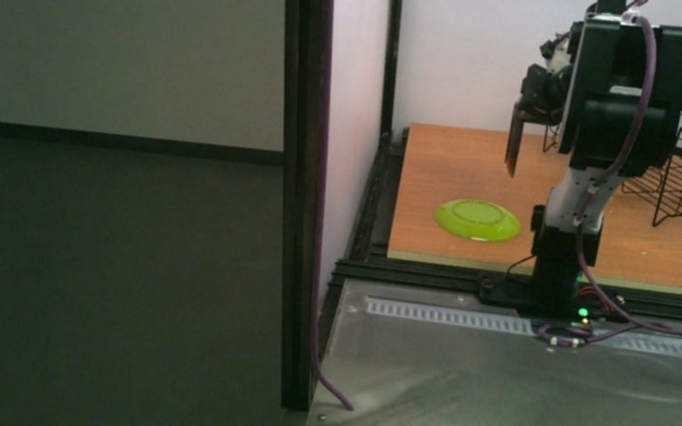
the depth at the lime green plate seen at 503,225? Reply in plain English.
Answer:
I'd estimate 0.972 m.
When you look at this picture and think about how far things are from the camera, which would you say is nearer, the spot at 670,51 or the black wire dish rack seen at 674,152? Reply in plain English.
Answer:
Pretty sure it's the spot at 670,51.
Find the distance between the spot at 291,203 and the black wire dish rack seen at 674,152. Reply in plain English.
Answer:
Roughly 0.774 m.
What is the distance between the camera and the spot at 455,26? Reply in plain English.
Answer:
It's about 1.407 m away.
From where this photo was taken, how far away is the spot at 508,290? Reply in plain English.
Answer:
0.800 m, roughly.
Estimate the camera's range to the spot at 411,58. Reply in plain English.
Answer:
Depth: 1.457 m.
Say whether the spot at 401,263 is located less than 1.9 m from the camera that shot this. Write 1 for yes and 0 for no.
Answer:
1
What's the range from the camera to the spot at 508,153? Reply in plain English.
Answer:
The depth is 0.972 m.
